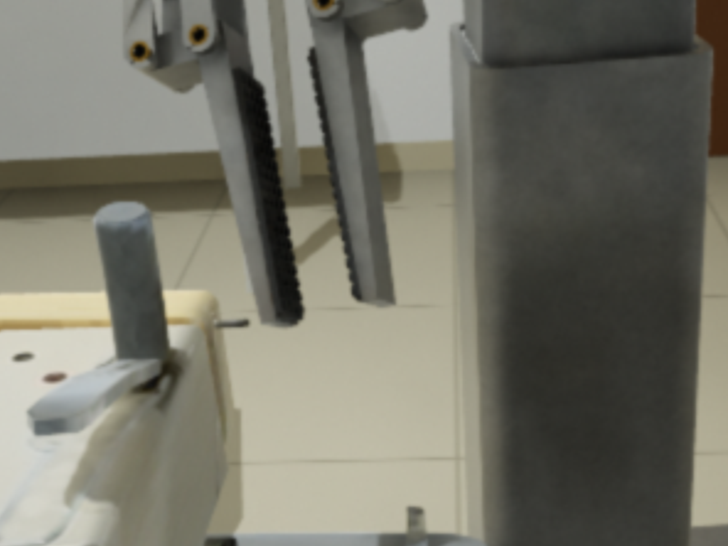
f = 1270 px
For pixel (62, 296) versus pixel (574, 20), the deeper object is pixel (574, 20).
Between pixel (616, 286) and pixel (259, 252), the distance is 18 inches.
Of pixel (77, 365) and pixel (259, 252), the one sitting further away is pixel (259, 252).
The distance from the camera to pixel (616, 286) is 31 inches.
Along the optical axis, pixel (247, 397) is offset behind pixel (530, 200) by 60 inches.
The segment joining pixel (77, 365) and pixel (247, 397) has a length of 81 inches.
